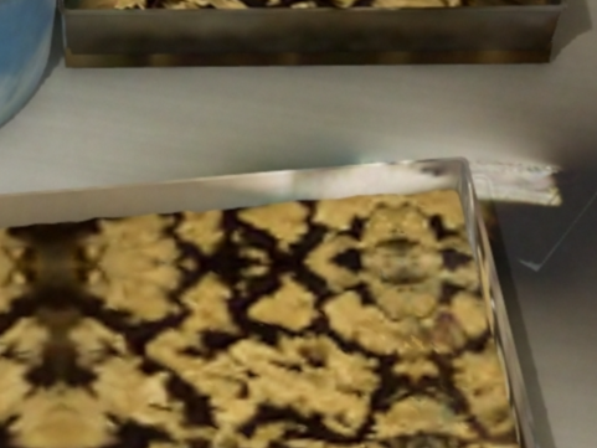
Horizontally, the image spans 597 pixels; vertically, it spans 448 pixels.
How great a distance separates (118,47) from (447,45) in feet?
0.692

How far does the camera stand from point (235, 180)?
7.831 feet

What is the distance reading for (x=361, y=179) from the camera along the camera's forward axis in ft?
7.890

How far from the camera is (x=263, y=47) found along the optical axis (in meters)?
2.495

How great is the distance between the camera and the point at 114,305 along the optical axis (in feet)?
7.694

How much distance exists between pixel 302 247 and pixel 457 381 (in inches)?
5.32

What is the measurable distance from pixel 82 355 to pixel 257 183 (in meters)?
0.164

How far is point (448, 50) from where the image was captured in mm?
2511

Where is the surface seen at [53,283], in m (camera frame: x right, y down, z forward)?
(-0.147, 0.036, 2.352)

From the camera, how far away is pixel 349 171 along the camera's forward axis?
2399 millimetres

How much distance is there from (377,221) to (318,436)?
17.4 centimetres

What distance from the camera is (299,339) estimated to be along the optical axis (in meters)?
2.337

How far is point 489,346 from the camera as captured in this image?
7.688 ft

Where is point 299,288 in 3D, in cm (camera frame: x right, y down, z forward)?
(0.1, 3.9, 236.4)
